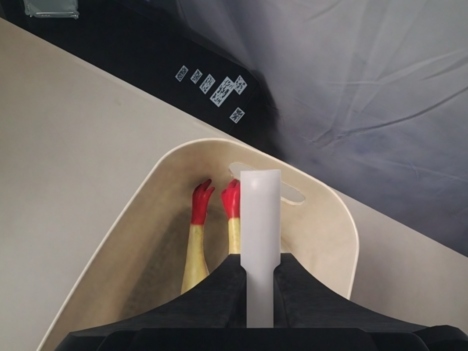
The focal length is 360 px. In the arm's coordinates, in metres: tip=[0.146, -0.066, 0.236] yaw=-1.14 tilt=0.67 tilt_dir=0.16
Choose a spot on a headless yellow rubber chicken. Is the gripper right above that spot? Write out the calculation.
Headless yellow rubber chicken: pixel (200, 194)
Spot straight below the gripper: (205, 326)
Offset right in the picture ≈ -0.014 m
Offset up in the picture ≈ 0.115 m
Picture right, in the arm's axes = (cos(yaw), sin(yaw)) = (cos(-1.14), sin(-1.14)) = (0.418, -0.909)
Picture up, in the arm's axes = (-sin(yaw), cos(yaw)) = (0.909, 0.418)
Move = offset right × picture right + offset up × picture up = -0.014 × (0.418, -0.909) + 0.115 × (0.909, 0.418) = (0.099, 0.061) m
New position = tip + move = (0.146, -0.066) + (0.099, 0.061) = (0.245, -0.005) m
Length of the move = √(0.099² + 0.061²) = 0.116 m
Lined up (within 0.02 m)? 0.116 ≥ 0.02, so no
